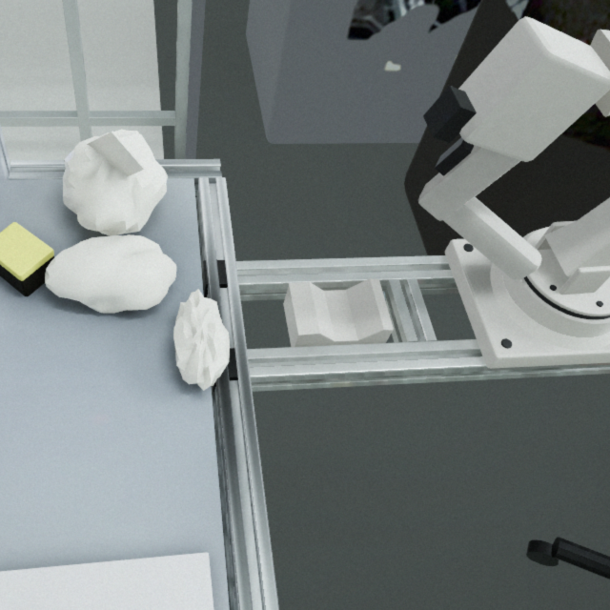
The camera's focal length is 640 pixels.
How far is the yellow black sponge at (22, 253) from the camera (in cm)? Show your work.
Physical size ≈ 5.1 cm
Edges: (3, 278), (36, 237)
Size in the image = sqrt((36 - 3)^2 + (278 - 237)^2) = 53 px
Distance = focal length * physical size / size in the image = 640 * 5.1 / 53 = 61.6 cm
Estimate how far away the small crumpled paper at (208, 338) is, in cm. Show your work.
Physical size ≈ 4.6 cm
Edges: (174, 342), (228, 336)
Size in the image = sqrt((228 - 174)^2 + (342 - 336)^2) = 54 px
Distance = focal length * physical size / size in the image = 640 * 4.6 / 54 = 54.5 cm
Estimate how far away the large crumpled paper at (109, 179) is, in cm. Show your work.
Physical size ≈ 9.9 cm
Edges: (83, 140), (142, 228)
Size in the image = sqrt((142 - 83)^2 + (228 - 140)^2) = 106 px
Distance = focal length * physical size / size in the image = 640 * 9.9 / 106 = 59.8 cm
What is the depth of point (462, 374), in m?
0.616
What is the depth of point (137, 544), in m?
0.480
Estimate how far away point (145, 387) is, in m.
0.554
